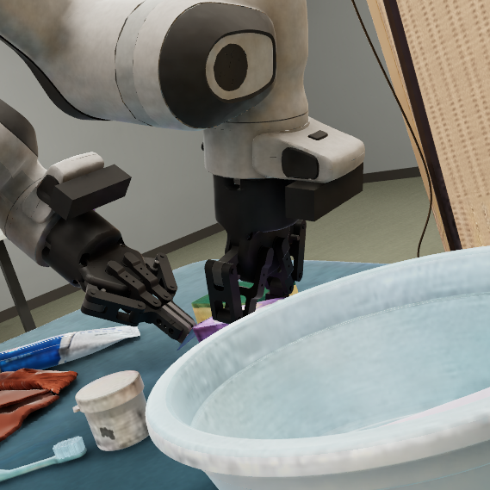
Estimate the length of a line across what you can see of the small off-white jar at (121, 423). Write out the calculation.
Actual span ~ 3.4 cm
Endpoints: (115, 407), (131, 445)
Span in pixels = sqrt((131 - 115)**2 + (445 - 407)**2) = 41 px
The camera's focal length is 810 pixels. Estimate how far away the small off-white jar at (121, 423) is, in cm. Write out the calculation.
Distance from the camera = focal length * actual span / span in pixels = 810 * 3.4 / 41 = 67.2 cm
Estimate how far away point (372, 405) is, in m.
0.523
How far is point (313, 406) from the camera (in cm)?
52.2
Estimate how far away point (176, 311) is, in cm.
80.5
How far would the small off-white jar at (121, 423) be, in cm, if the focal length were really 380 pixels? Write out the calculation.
Distance from the camera = focal length * actual span / span in pixels = 380 * 3.4 / 41 = 31.5 cm
